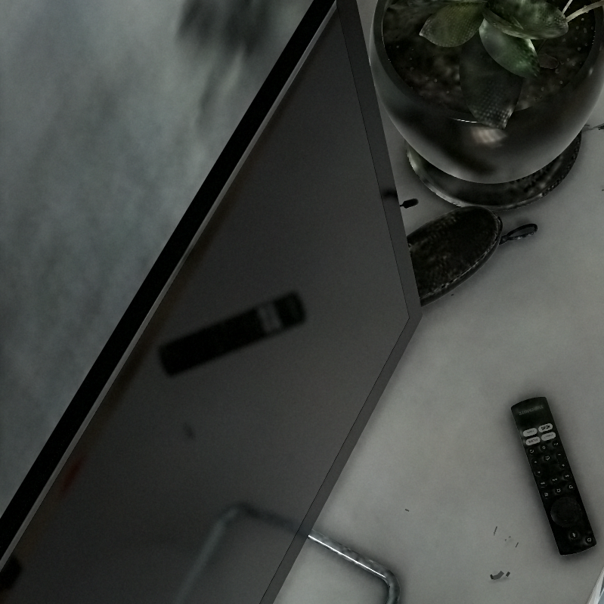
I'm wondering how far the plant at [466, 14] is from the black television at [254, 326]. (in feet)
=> Roughly 1 ft in a straight line.
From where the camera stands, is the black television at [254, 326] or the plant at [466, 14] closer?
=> Pretty sure it's the black television.
